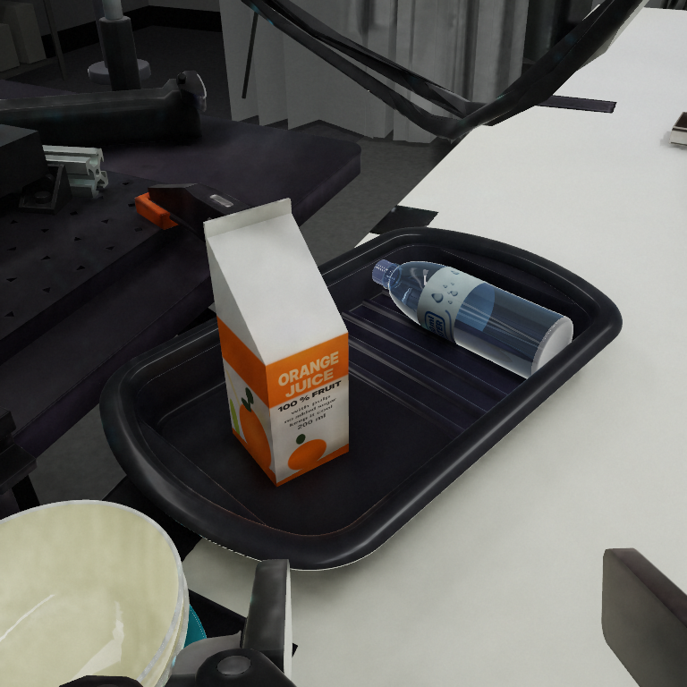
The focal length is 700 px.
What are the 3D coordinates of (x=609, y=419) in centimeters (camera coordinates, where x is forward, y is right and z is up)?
(33.3, 12.7, -3.6)

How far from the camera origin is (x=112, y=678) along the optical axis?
10.4 centimetres

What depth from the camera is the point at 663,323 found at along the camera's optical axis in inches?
15.65

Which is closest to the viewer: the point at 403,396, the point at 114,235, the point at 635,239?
the point at 403,396

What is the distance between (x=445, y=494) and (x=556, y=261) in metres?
0.220

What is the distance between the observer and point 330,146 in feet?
1.878

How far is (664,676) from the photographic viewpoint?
0.421ft

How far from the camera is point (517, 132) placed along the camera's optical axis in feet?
2.144

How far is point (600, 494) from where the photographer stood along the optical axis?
11.65 inches

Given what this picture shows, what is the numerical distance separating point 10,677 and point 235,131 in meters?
0.475

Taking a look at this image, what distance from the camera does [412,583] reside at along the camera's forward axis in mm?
262

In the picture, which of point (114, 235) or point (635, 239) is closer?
point (114, 235)

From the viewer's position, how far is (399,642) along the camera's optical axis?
0.243 metres

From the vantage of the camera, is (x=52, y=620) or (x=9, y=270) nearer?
(x=52, y=620)

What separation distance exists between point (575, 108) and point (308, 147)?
1.004 feet

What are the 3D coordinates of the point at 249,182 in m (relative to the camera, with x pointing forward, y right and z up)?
(0.515, -0.069, 0.119)

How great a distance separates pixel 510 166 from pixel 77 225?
35.0 centimetres
